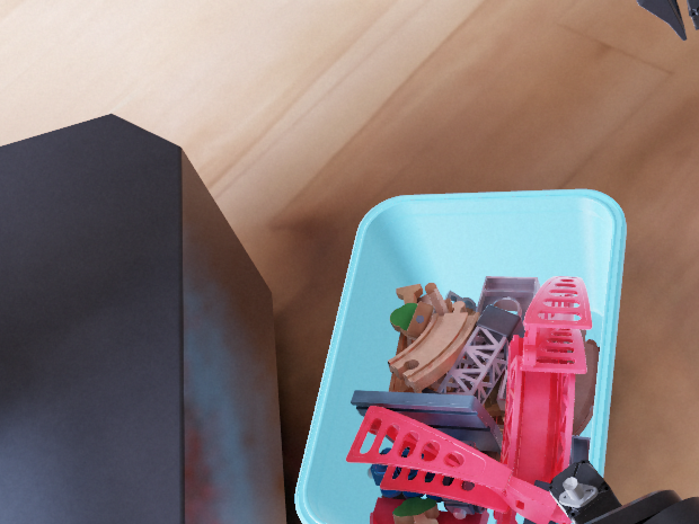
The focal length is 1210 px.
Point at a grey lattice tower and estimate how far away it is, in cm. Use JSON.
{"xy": [496, 330], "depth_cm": 97.3}
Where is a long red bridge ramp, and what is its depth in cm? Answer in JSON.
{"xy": [488, 479], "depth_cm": 84.9}
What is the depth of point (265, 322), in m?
1.077
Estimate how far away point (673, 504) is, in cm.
45.6
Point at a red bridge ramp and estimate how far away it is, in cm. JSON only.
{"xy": [560, 299], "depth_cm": 91.6}
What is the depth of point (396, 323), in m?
1.023
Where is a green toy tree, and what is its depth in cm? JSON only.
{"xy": [426, 511], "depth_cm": 93.0}
